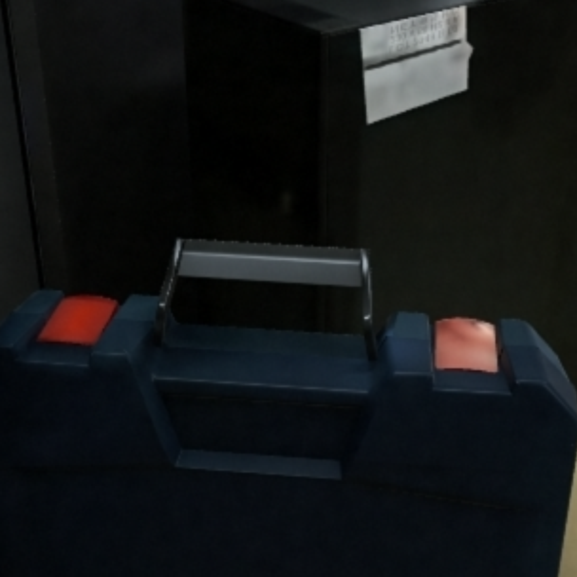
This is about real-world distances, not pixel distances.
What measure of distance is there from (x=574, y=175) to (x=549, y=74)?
0.343 feet

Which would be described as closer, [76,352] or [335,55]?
[76,352]

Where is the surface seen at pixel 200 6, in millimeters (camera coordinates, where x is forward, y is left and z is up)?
(831, 65, 208)

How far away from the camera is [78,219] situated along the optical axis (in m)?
0.93

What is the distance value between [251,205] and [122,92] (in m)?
0.15

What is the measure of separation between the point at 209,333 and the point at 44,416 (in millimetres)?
116

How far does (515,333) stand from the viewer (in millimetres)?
676

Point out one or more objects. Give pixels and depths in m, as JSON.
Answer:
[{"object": "dark blue tool box", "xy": [441, 536], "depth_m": 0.670}]

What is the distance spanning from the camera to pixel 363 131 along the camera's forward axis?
0.78 m

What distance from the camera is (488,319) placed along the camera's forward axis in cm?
94.5

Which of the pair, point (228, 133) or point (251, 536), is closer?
point (251, 536)

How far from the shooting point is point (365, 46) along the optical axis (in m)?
0.75

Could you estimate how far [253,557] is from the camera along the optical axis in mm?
692

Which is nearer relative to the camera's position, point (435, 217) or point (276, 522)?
point (276, 522)

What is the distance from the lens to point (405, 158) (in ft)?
2.67

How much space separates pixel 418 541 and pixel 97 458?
0.663 feet

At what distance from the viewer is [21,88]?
33.54 inches

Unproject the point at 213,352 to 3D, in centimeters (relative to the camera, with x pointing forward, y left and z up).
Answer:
(67.8, 4.6, -3.9)
